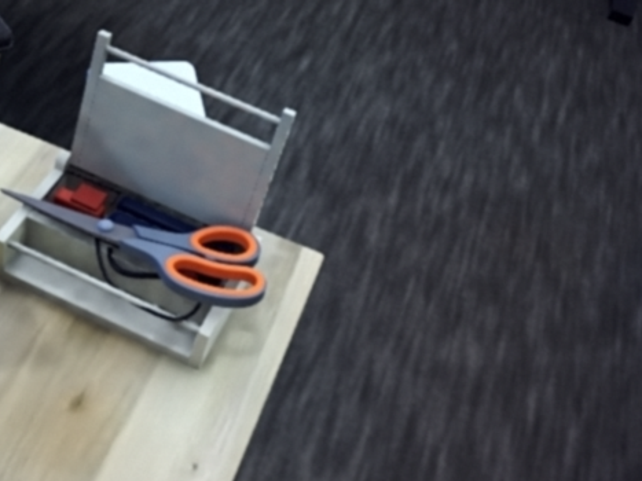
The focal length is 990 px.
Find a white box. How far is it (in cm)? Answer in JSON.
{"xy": [165, 161], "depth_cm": 77.8}
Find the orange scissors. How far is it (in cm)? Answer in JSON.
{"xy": [172, 253], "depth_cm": 74.6}
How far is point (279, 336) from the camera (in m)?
0.80
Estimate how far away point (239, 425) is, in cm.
73.2
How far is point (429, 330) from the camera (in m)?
2.02
